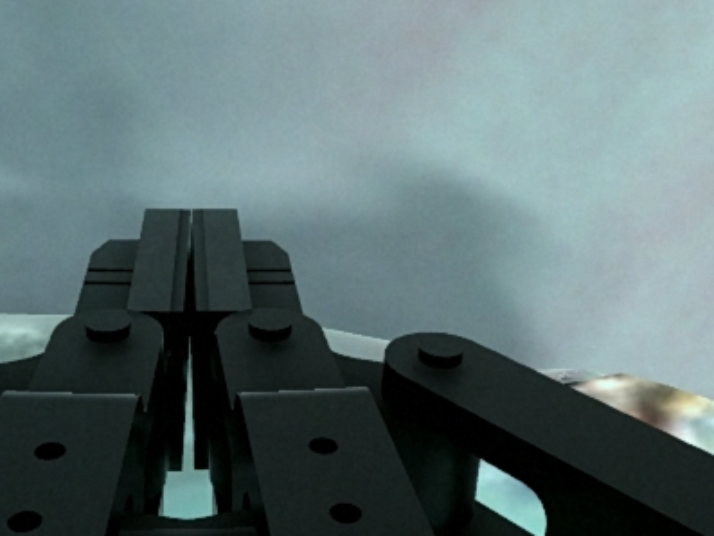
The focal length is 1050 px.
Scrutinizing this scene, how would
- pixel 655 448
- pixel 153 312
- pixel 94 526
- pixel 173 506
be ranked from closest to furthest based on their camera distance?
pixel 94 526 → pixel 655 448 → pixel 153 312 → pixel 173 506

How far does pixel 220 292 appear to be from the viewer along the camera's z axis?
128mm

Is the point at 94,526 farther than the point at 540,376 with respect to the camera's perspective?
No

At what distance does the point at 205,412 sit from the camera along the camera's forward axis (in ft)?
0.42

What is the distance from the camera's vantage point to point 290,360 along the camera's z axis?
112 millimetres

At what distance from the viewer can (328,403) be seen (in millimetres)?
95

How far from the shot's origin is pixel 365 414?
0.308 ft

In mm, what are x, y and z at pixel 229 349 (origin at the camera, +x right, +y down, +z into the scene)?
(-14, 9, 113)

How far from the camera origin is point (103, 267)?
0.14m

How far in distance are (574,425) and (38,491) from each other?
51 millimetres

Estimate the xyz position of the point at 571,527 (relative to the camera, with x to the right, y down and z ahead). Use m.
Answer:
(0.020, 0.024, 0.100)

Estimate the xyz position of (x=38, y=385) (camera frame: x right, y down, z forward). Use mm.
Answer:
(-31, 12, 104)

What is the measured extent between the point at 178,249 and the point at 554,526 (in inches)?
2.47

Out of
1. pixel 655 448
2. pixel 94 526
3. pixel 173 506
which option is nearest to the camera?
pixel 94 526

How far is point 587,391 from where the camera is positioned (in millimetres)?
157

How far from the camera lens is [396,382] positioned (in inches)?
4.40

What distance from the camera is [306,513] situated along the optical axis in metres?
0.08

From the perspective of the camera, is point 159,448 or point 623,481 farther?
point 159,448

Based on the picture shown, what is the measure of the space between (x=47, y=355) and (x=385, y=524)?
46 millimetres

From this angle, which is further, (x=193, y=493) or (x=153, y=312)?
(x=193, y=493)

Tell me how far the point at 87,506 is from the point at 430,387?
0.134 ft

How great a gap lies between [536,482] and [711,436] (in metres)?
0.07

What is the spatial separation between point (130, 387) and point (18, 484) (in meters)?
0.02
